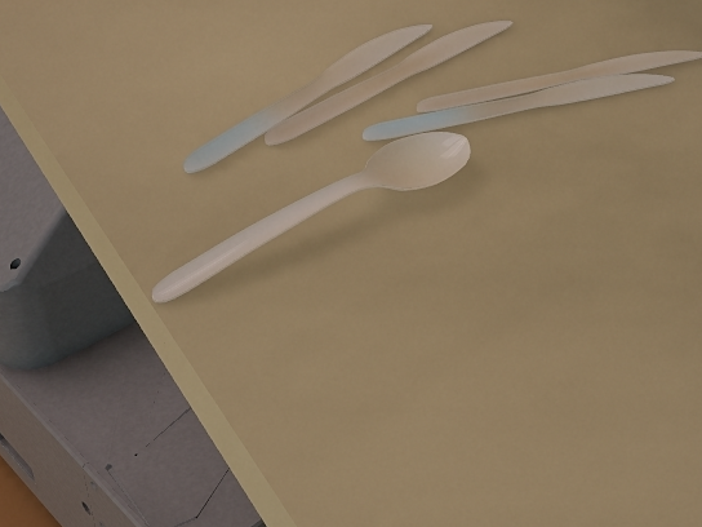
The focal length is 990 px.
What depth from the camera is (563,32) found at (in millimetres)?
507

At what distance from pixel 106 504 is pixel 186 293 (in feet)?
2.037

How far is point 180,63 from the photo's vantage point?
1.510 ft

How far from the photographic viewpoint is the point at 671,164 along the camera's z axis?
1.390ft

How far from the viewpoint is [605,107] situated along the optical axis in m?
0.455

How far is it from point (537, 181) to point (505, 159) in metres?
0.019

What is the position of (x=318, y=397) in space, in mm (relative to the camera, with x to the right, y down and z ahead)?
(-10, 42, 317)

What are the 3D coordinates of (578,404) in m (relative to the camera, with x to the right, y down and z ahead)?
(0.075, 0.047, 0.319)

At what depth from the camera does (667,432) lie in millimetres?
311

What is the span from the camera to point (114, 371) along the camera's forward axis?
1003mm

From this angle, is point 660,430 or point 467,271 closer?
point 660,430

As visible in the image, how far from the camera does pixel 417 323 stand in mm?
344

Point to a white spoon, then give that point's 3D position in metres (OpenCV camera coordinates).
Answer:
[430, 150], at (0.033, -0.047, 0.414)

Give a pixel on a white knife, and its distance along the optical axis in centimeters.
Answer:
(196, 159), 40.4 centimeters

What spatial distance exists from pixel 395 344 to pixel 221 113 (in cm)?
15.1

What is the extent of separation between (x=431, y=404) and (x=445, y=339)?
0.099ft

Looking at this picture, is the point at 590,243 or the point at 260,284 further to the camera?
the point at 590,243

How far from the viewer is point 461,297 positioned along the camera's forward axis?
1.162 ft
